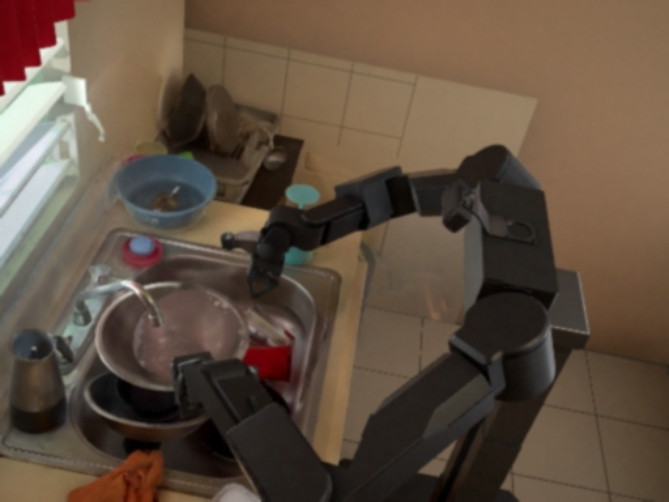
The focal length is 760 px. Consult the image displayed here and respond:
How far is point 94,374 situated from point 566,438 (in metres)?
1.76

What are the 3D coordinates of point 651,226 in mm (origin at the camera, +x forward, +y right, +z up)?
(2584, 1078, 82)

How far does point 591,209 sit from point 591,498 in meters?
0.95

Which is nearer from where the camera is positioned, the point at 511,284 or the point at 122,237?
the point at 511,284

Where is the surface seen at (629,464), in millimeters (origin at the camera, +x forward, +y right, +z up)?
(2601, 1009, -732)

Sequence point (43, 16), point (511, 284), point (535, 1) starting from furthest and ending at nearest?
point (535, 1), point (43, 16), point (511, 284)

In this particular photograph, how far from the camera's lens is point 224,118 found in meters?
2.38

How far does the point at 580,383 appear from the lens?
2.85 meters

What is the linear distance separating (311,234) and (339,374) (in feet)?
0.96

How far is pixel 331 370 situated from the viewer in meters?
1.56

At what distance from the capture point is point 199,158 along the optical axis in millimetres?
2333

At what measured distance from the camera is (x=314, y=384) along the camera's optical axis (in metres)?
1.52

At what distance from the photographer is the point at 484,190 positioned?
50.31 inches

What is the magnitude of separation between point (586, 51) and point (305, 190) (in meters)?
1.05

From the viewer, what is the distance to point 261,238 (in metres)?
1.54

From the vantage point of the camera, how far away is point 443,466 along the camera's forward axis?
8.152 feet

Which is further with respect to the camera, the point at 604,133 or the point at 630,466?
the point at 630,466

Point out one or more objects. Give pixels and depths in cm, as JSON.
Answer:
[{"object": "chrome tap spout", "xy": [145, 297], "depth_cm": 133.4}, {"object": "red lid", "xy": [157, 255], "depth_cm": 173.3}, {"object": "blue basin", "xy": [127, 186], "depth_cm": 184.3}, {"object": "metallic coffee pot", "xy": [38, 356], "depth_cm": 133.6}, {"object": "plate", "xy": [222, 103], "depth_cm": 238.7}]
